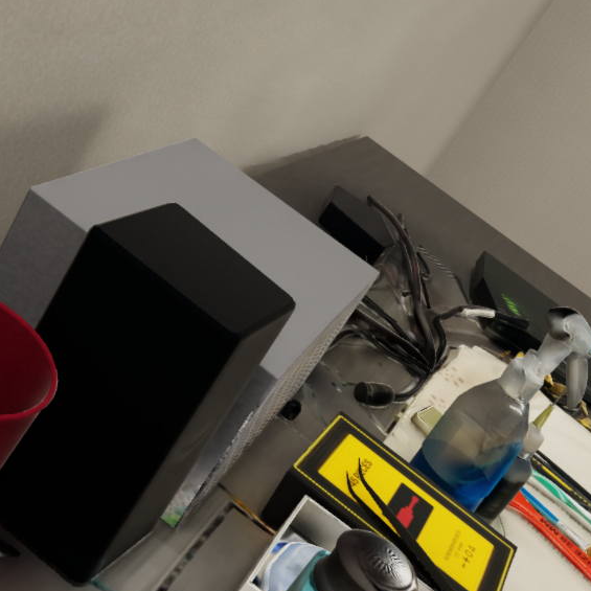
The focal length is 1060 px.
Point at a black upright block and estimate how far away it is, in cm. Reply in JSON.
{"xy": [89, 460], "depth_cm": 47.9}
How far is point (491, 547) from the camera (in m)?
0.663
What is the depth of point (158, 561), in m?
0.551
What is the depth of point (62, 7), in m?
0.612
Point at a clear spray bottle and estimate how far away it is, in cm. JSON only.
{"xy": [480, 448], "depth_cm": 67.8}
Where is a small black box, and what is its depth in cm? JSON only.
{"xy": [342, 217], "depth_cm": 107.7}
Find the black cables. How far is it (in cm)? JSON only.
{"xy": [381, 335], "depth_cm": 90.0}
